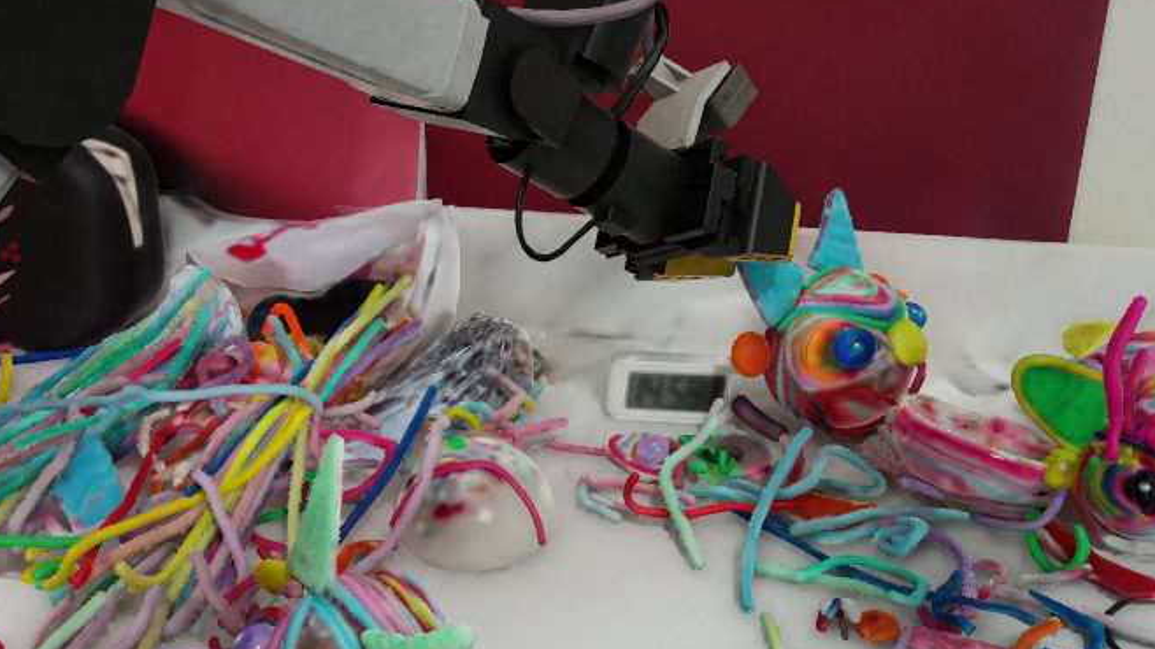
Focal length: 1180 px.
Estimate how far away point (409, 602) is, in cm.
47.5
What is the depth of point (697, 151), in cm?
69.3
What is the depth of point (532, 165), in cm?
64.0
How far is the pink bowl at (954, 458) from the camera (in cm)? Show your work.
Actual size ≈ 11.2 cm
Opposite edges: (872, 435), (1047, 484)
Apparent size = √((1047 − 872)² + (484 − 435)²) = 182 px
Depth = focal length × actual size ÷ apparent size = 1180 × 11.2 ÷ 182 = 72.6 cm
